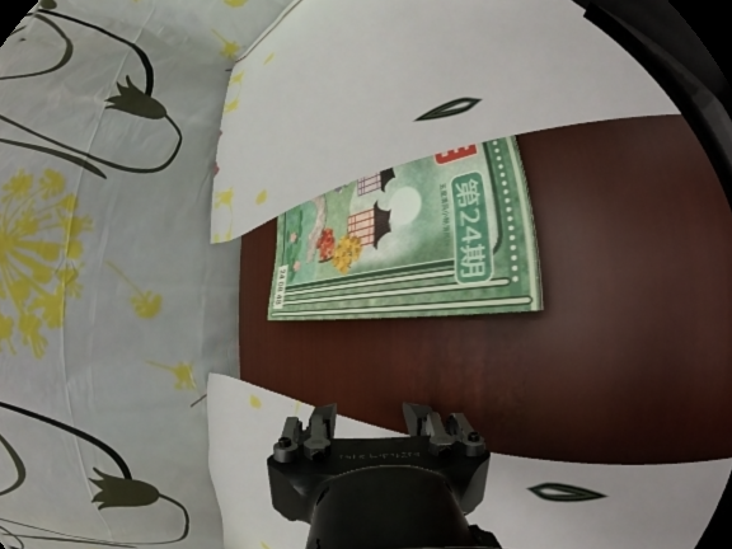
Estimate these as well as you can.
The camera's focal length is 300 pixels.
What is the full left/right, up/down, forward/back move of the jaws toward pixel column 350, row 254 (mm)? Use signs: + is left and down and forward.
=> 16, -124, 36
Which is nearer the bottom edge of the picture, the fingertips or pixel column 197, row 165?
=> the fingertips
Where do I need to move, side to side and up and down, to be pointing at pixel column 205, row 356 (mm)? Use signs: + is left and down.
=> 238, -4
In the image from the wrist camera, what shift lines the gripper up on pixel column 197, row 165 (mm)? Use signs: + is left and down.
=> 264, -303
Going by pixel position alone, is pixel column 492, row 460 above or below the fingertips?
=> below
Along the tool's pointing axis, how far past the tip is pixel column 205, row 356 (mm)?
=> 181
